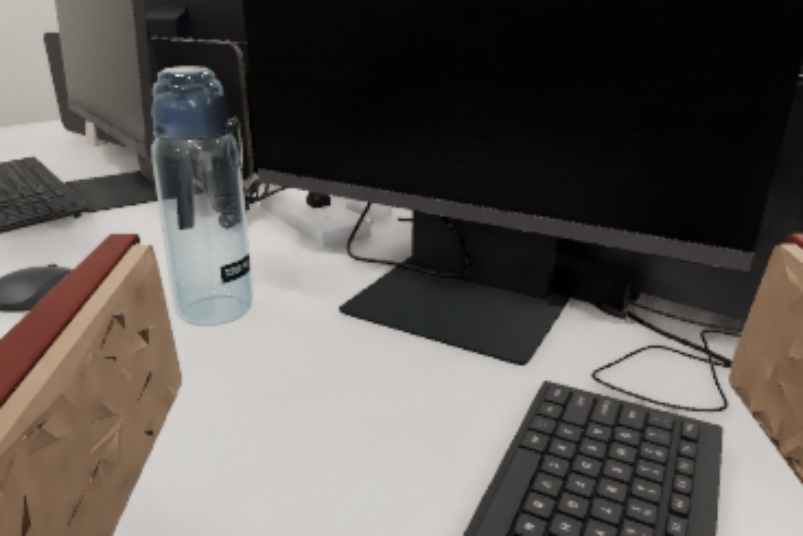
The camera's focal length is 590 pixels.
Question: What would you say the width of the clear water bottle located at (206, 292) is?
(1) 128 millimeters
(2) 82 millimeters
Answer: (2)

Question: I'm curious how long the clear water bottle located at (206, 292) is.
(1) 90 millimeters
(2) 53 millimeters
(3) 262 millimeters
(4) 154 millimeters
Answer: (3)

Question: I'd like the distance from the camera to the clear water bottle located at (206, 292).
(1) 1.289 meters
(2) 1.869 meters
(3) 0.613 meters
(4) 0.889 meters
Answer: (3)

